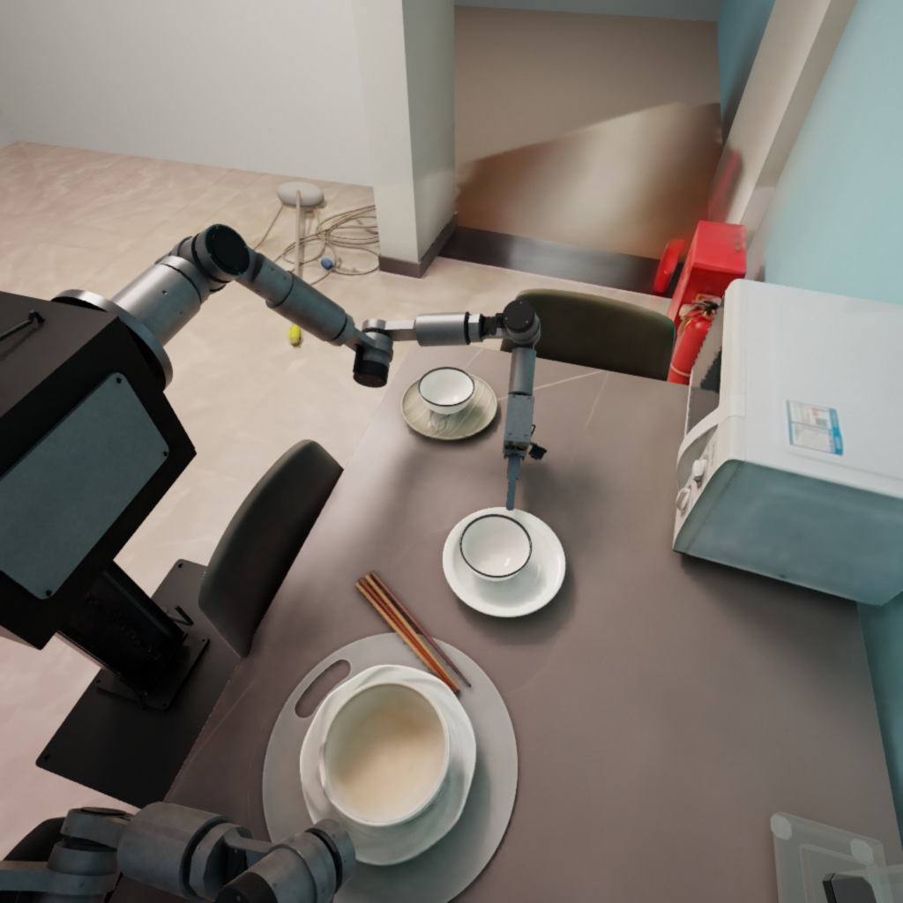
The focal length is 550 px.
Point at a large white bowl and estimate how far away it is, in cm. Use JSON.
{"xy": [381, 766], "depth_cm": 70.8}
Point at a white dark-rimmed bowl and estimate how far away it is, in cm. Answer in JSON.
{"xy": [509, 554], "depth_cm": 91.1}
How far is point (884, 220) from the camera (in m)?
1.20
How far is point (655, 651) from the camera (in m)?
0.82
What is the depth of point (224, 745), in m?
0.75
